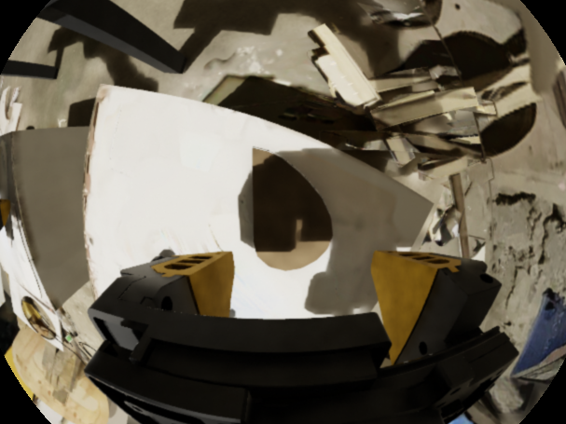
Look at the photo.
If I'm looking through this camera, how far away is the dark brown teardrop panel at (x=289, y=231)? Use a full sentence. Measured from the camera, the dark brown teardrop panel at (x=289, y=231) is 154 mm away.
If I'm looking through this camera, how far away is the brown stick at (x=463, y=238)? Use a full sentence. Measured from the camera, the brown stick at (x=463, y=238) is 451 mm away.
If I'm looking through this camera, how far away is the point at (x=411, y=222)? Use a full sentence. Measured from the camera, the point at (x=411, y=222) is 155 mm away.
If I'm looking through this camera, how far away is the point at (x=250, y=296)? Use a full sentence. Measured from the camera, the point at (x=250, y=296) is 176 mm away.
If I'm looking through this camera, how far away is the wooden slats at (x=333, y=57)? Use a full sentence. Measured from the camera, the wooden slats at (x=333, y=57) is 313 mm away.
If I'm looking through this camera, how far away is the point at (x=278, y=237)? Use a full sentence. Measured from the camera, the point at (x=278, y=237) is 156 mm away.
